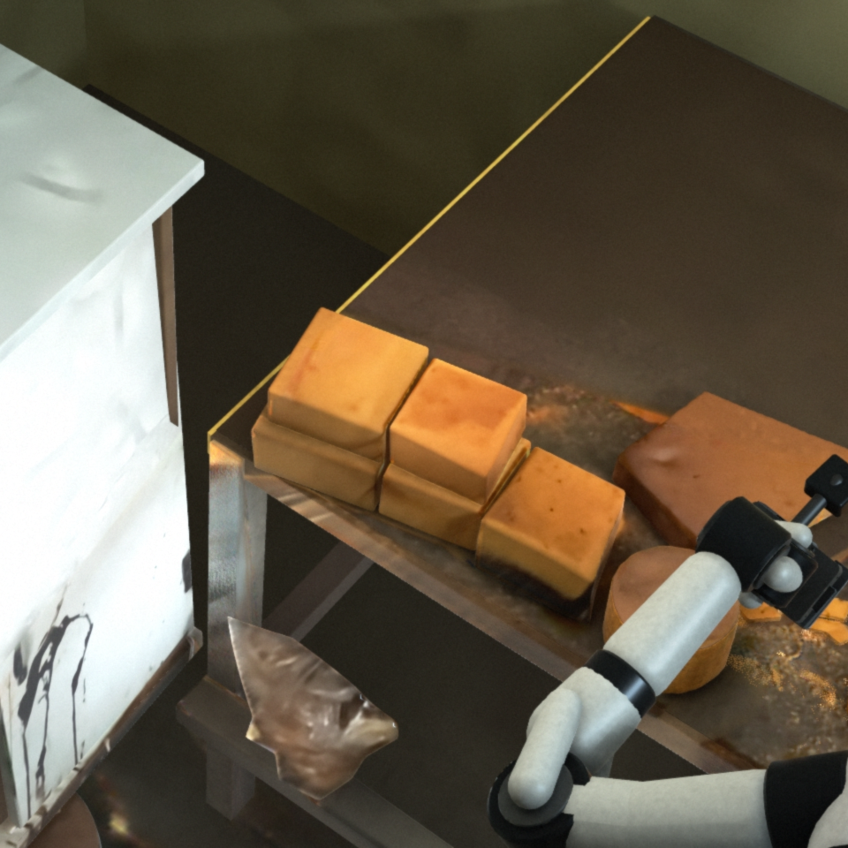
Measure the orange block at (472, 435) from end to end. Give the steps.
Physical size ≈ 12.6 cm
Edges: (405, 402), (511, 455)
Apparent size = √((511 - 405)² + (455 - 402)²) = 119 px
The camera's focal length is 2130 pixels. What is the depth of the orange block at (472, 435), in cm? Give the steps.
Distance = focal length × physical size / apparent size = 2130 × 12.6 / 119 = 225.5 cm
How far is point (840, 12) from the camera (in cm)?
273.1
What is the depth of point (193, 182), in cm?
200.5
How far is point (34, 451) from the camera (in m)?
2.058
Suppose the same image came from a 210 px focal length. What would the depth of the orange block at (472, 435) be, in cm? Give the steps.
Distance = focal length × physical size / apparent size = 210 × 12.6 / 119 = 22.2 cm
